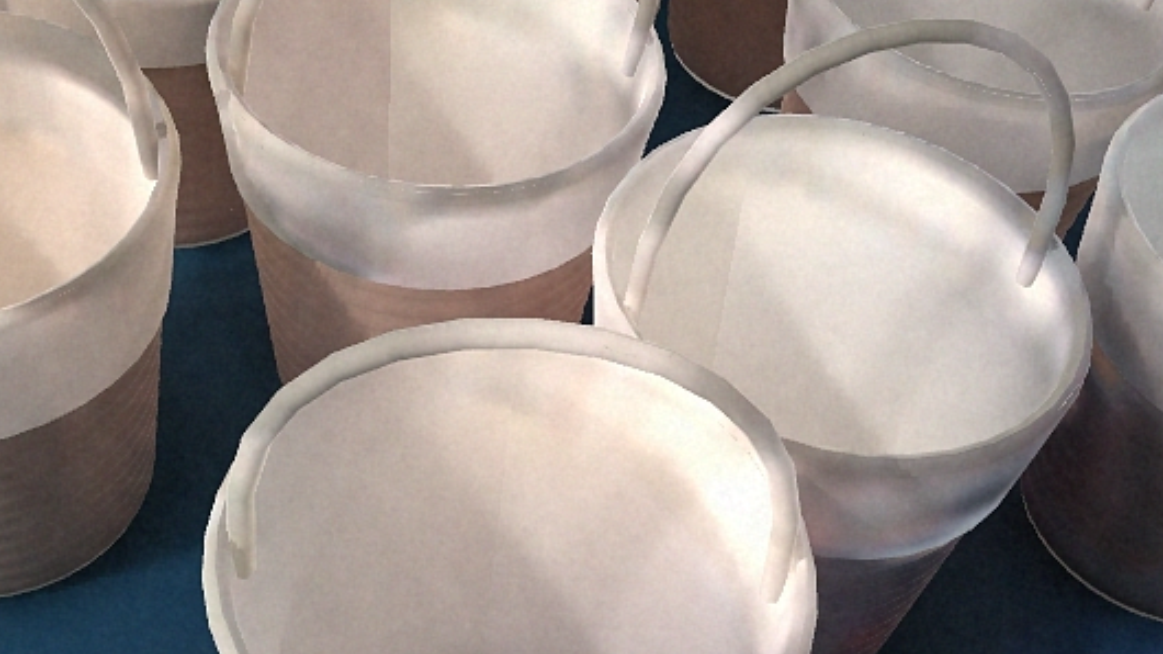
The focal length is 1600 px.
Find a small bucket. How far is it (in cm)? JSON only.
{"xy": [457, 591], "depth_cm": 25.1}
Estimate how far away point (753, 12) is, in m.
0.360
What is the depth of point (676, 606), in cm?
23.2
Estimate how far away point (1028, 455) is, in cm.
22.3
